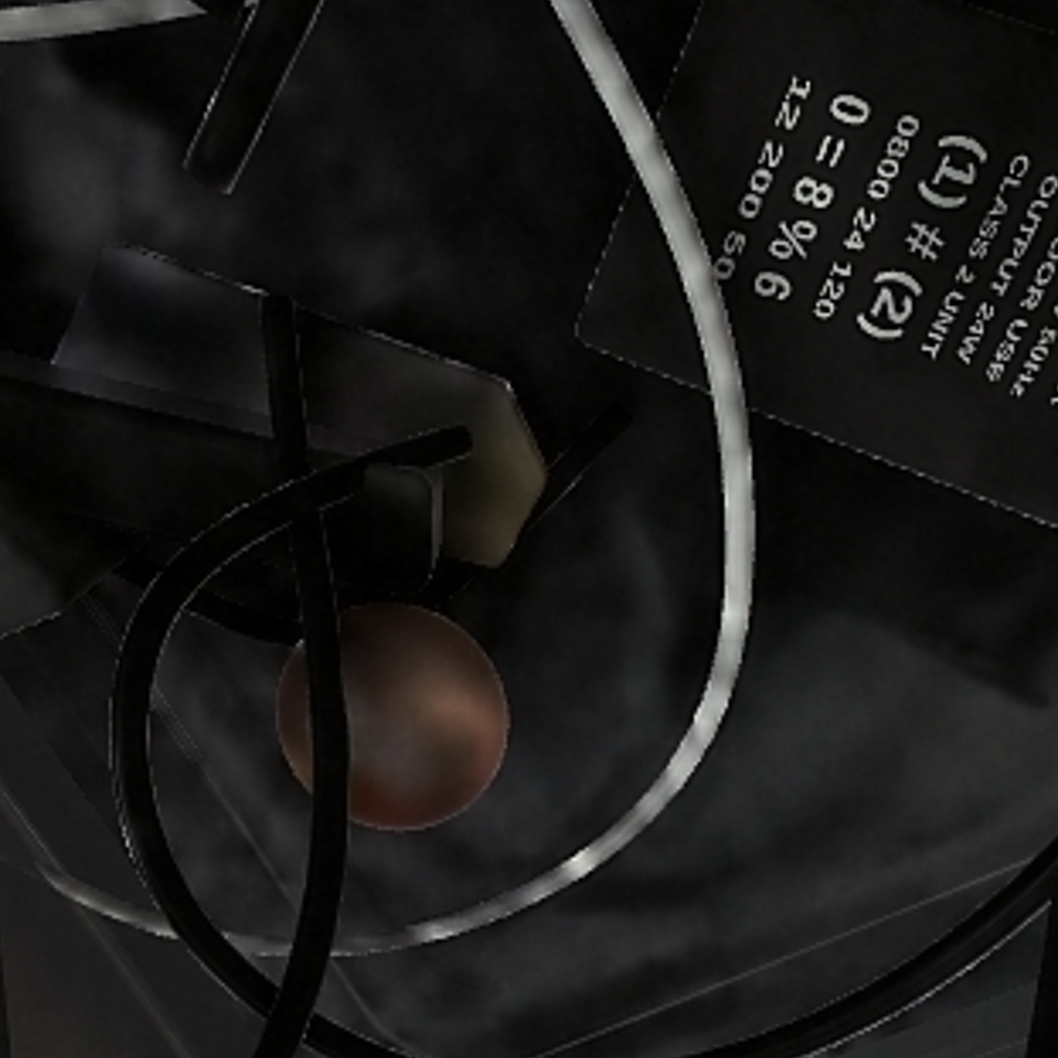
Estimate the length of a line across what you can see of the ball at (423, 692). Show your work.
Physical size ≈ 3.1 cm
Edges: (417, 606), (434, 826)
Size in the image = √((434 - 417)² + (826 - 606)²) = 221 px
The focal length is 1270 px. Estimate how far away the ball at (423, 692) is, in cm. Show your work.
Depth = focal length × physical size / size in the image = 1270 × 3.1 / 221 = 17.8 cm
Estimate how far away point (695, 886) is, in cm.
22.3
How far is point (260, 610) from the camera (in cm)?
21.5
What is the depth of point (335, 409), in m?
0.195
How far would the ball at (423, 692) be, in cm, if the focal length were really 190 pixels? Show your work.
Depth = focal length × physical size / size in the image = 190 × 3.1 / 221 = 2.7 cm
